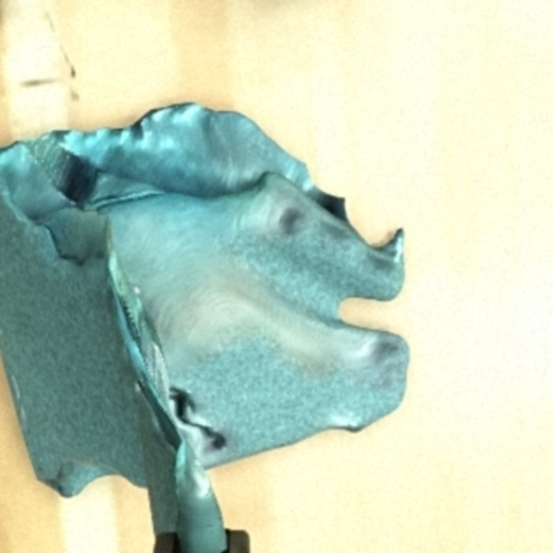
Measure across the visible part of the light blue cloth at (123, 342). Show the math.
Physical size ≈ 18.9 cm
Edge pixels: (29, 455), (285, 151)
Size in the image = √((285 − 29)² + (455 − 151)²) = 397 px
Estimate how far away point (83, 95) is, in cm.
32.1
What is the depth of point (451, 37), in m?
0.333
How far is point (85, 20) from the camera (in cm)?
31.7
